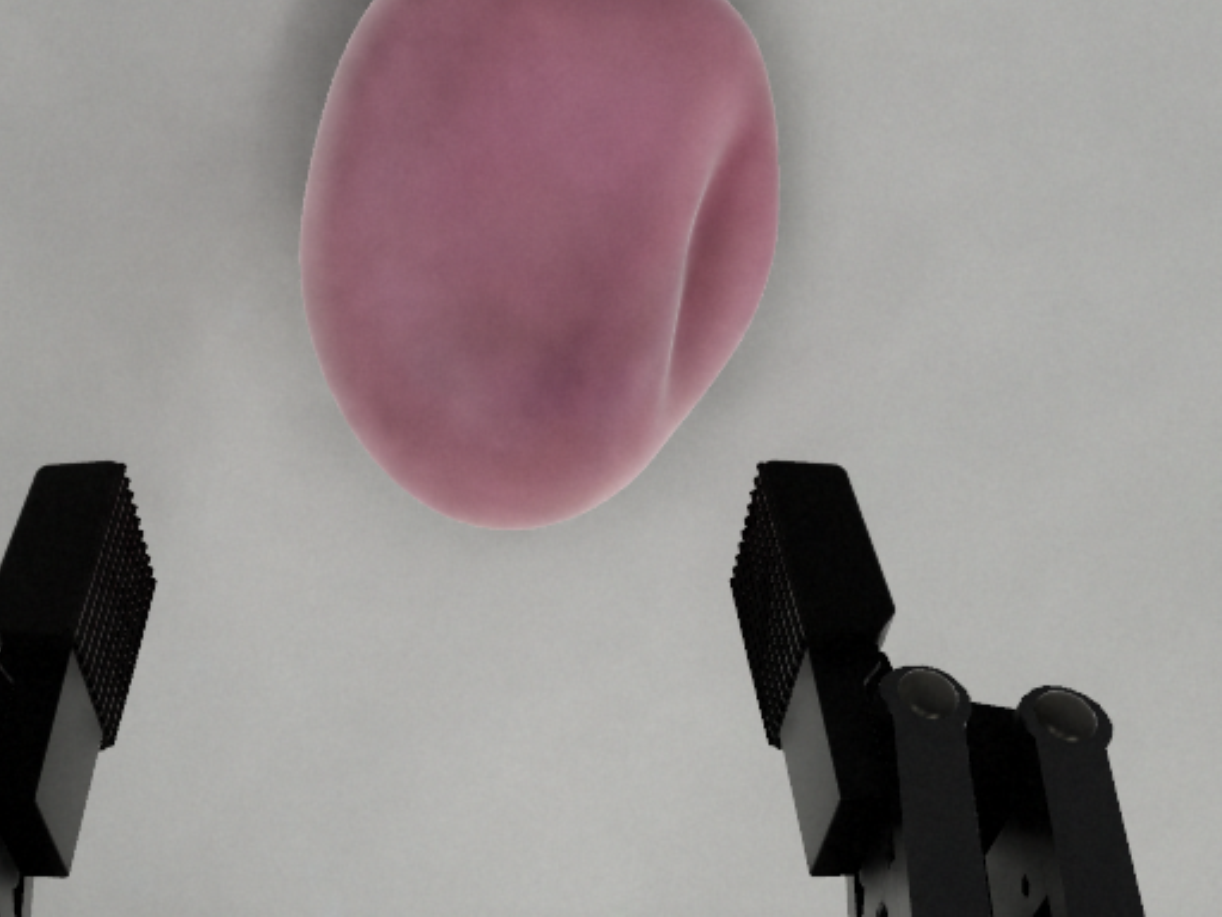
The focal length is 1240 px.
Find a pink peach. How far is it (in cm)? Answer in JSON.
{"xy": [542, 292], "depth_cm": 13.0}
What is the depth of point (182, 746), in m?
0.21
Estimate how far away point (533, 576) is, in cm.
19.7
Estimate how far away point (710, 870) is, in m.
0.22
